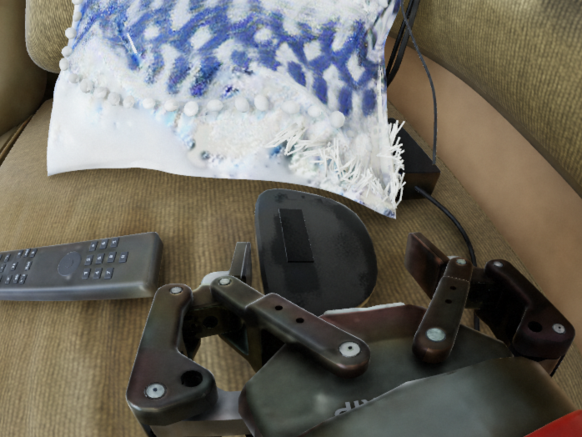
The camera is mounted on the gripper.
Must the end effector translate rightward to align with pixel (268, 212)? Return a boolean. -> false
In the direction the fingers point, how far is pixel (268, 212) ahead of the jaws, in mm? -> 26mm
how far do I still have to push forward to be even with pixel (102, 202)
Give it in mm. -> 85mm
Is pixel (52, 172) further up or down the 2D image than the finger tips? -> up
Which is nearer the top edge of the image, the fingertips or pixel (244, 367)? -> the fingertips
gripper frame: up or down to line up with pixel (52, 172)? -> up
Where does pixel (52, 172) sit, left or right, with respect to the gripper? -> left
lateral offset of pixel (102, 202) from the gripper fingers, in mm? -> 185mm to the left
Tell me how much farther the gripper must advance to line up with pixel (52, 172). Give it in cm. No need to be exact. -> 13cm
